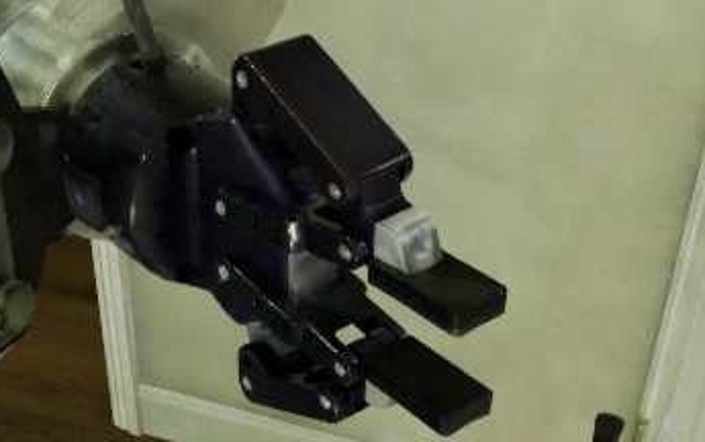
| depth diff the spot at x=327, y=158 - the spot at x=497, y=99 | -130.7 cm |
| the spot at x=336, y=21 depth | 165.7 cm |
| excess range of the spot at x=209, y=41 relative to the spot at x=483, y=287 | 12.8 cm |
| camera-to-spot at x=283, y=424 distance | 208.8 cm |
